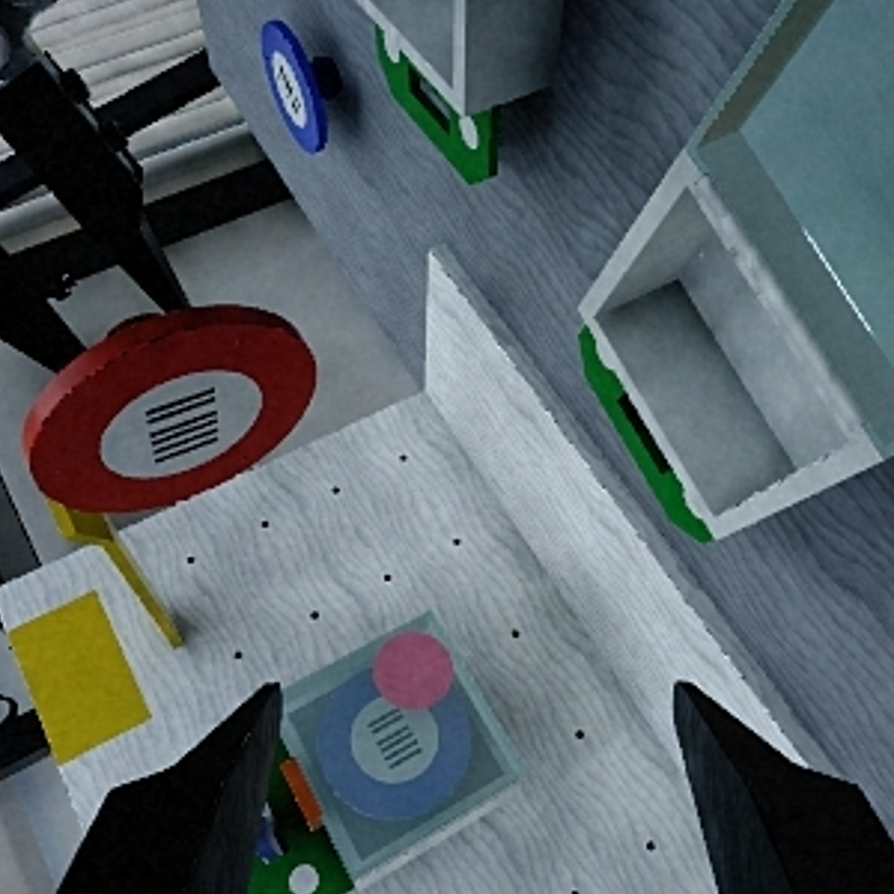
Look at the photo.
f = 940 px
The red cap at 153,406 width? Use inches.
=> 2.3in.
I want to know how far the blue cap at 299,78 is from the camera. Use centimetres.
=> 42.2cm.
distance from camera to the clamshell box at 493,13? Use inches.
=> 10.0in.
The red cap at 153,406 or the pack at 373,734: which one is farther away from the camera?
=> The pack.
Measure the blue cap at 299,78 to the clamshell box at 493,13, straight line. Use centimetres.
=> 19.5cm.
